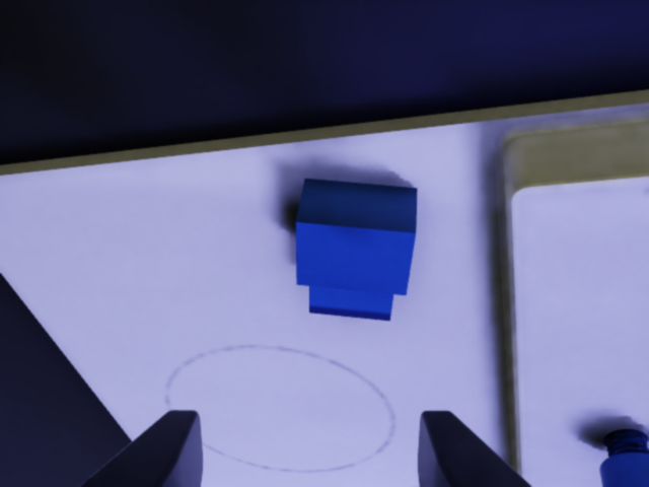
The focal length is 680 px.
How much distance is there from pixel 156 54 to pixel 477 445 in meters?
0.08

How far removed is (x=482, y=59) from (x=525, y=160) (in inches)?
0.72

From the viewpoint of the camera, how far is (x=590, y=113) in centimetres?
10.9

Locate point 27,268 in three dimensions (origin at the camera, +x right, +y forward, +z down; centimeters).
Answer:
(-6.7, 15.4, 0.6)

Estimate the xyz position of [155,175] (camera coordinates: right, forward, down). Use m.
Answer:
(-0.032, 0.129, -0.013)

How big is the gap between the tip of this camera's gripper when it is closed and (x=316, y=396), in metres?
0.08

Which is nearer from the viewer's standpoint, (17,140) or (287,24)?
(287,24)

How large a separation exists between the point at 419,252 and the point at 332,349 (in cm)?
3.9

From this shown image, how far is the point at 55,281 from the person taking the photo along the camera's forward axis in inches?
6.13

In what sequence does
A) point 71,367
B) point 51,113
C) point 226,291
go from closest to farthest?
point 51,113, point 226,291, point 71,367

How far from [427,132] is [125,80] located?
55mm

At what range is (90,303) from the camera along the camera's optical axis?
160mm

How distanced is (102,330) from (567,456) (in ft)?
0.37

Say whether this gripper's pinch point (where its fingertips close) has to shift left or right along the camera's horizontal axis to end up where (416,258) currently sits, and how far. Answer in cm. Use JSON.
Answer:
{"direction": "right", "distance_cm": 2.1}

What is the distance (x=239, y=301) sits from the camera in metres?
0.15

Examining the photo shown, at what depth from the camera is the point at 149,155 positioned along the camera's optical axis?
0.13m

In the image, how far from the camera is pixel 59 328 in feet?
0.55

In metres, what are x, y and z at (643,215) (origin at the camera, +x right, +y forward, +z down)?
(0.049, 0.104, -0.004)

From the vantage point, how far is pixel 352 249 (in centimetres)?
12.0

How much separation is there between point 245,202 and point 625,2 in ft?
0.24

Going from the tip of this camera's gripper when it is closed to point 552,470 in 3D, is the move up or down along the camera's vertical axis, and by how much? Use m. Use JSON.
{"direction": "down", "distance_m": 0.025}

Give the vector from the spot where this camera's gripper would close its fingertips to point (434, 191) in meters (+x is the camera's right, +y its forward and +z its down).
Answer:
(0.022, 0.026, -0.038)

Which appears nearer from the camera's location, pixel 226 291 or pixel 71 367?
pixel 226 291

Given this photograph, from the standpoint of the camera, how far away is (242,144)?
4.86 inches

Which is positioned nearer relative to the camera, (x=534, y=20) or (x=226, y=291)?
(x=534, y=20)

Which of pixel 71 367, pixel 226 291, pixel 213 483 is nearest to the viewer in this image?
pixel 226 291

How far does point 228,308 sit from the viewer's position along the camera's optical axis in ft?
0.51
